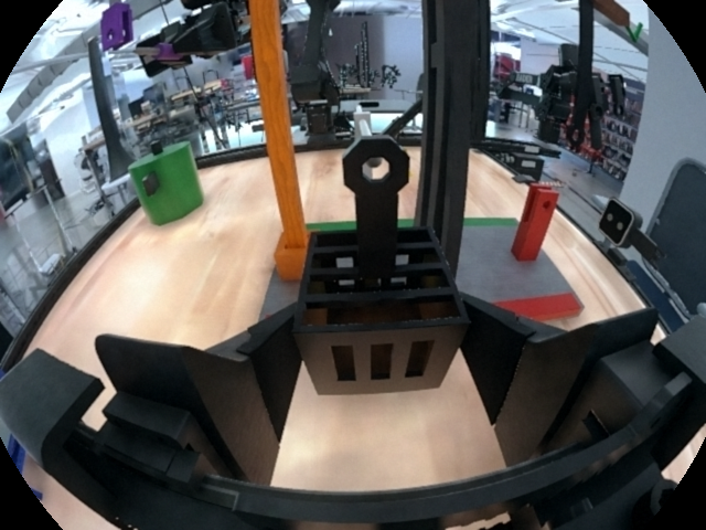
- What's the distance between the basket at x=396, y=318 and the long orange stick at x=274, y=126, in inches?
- 5.2 in
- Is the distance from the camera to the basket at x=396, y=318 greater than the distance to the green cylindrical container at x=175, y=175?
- no
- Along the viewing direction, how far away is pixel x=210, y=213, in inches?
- 13.6 in
